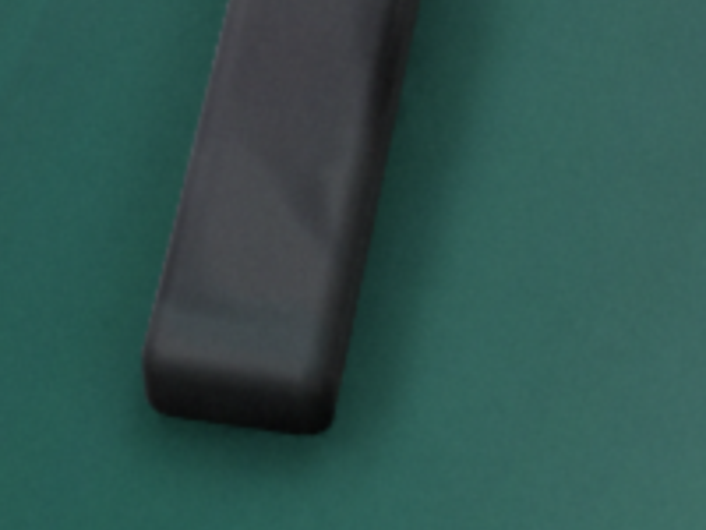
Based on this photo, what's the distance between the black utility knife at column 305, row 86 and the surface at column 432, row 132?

2 centimetres

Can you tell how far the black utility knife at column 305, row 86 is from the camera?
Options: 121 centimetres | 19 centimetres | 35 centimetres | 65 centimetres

65 centimetres

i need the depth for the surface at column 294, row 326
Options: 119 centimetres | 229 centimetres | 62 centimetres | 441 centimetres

62 centimetres

